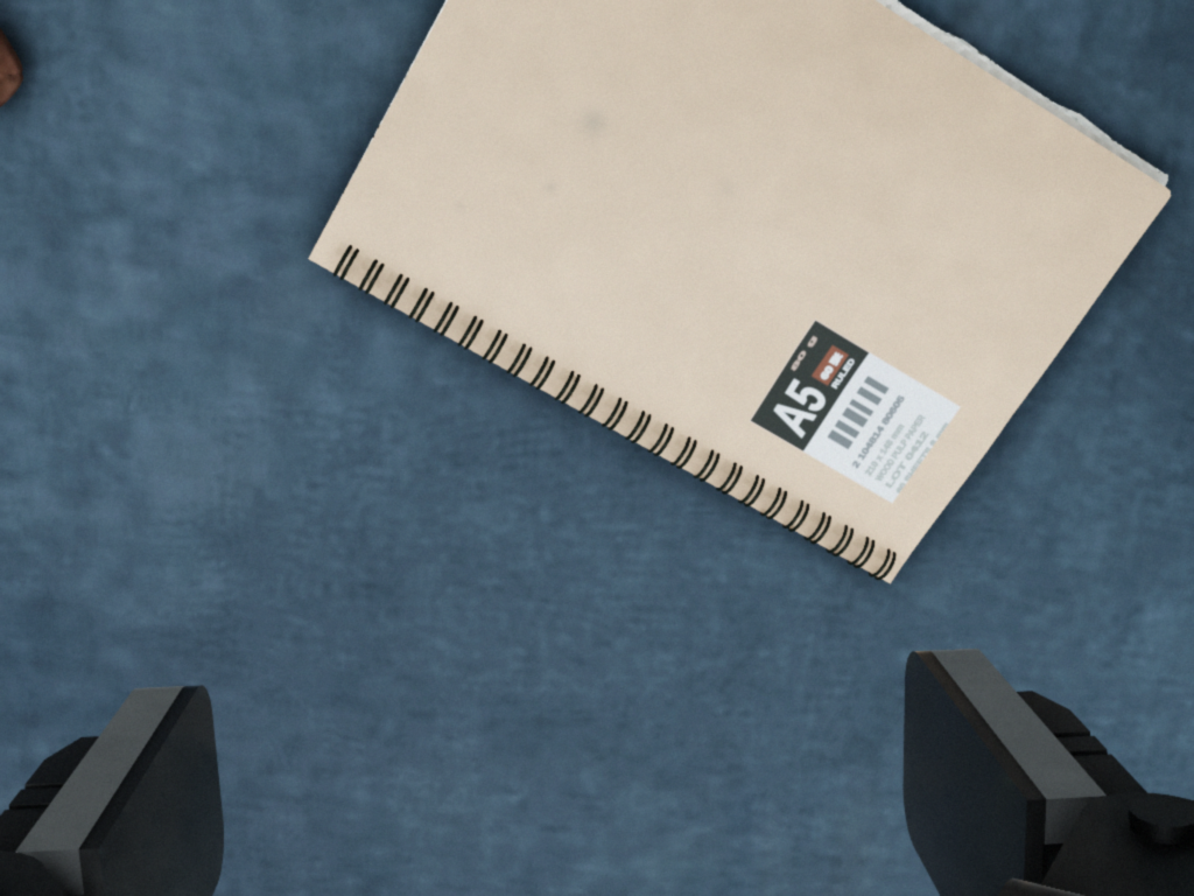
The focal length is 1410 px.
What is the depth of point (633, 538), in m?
0.458
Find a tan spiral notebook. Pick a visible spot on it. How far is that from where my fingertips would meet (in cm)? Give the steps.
Where the fingertips would meet: pixel (563, 743), depth ~ 15.3 cm
Tan spiral notebook: pixel (854, 309), depth ~ 43.1 cm
Forward = object depth - fingertip depth = 43.1 - 15.3 = 27.8 cm
Right of the fingertips ~ 8.2 cm
Down from the fingertips ~ -7.5 cm
Straight-line distance = sqrt(forward**2 + right**2 + down**2) = sqrt(27.8**2 + 8.2**2 + (-7.5)**2) = 29.9 cm
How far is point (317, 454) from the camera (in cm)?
44.5
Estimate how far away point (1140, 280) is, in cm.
44.6
